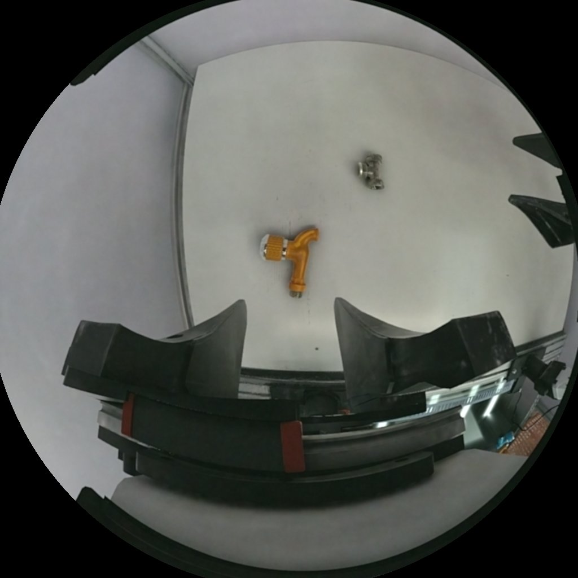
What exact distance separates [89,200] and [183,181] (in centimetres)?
18.4

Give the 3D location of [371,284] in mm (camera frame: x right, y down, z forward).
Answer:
(131, -8, 313)

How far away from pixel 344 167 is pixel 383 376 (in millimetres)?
315

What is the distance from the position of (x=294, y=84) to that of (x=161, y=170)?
315 mm

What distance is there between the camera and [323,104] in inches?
10.08

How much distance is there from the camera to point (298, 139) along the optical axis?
27.9 centimetres

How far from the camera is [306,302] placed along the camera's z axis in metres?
0.336

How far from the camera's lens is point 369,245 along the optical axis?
0.987 ft

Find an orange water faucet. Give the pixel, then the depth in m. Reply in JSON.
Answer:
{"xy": [271, 244], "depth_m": 0.286}

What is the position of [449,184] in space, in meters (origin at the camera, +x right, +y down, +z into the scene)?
(0.280, -0.182, 0.252)

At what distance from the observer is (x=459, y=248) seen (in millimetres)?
273

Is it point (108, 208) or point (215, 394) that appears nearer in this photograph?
point (215, 394)

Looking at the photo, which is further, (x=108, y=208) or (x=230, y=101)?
(x=230, y=101)

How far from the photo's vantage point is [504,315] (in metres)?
0.274

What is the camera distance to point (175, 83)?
27.2 cm

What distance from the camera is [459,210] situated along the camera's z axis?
259 millimetres

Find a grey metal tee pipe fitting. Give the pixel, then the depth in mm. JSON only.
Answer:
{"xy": [365, 171], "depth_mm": 255}

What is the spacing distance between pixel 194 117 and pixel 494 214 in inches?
24.73

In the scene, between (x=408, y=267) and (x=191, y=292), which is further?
(x=191, y=292)
